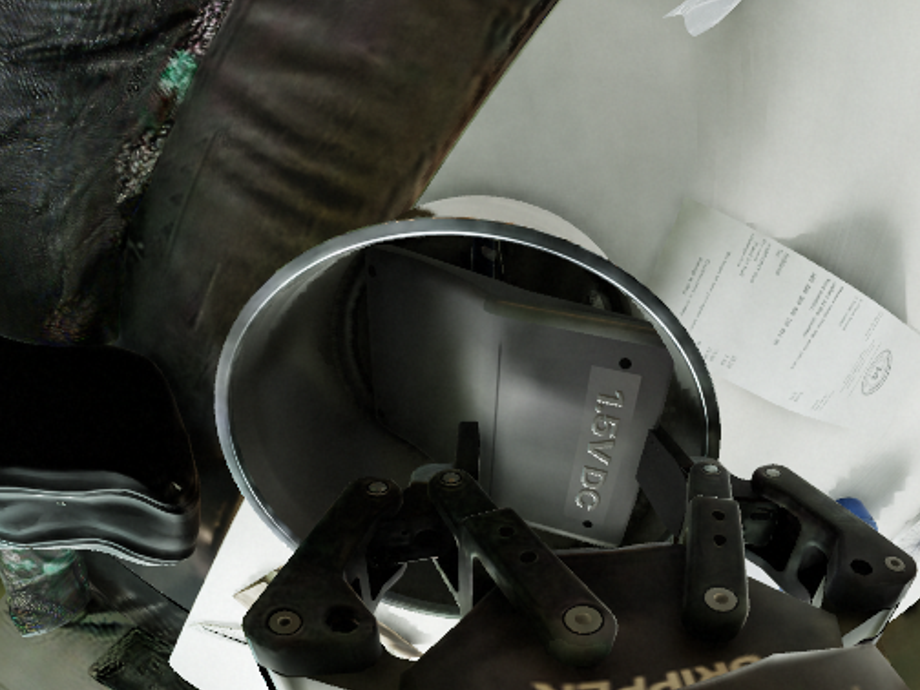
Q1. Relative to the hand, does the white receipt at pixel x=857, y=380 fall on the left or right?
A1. right

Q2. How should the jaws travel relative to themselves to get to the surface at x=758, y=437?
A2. right: 5.8 inches, down: 1.8 inches, forward: 3.0 inches

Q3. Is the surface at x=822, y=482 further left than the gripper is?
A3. nope

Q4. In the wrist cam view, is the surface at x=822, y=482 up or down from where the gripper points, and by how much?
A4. down: 3.6 inches

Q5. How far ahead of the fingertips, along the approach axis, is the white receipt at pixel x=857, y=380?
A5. 2.0 inches

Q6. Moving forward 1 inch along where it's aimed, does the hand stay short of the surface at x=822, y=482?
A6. yep

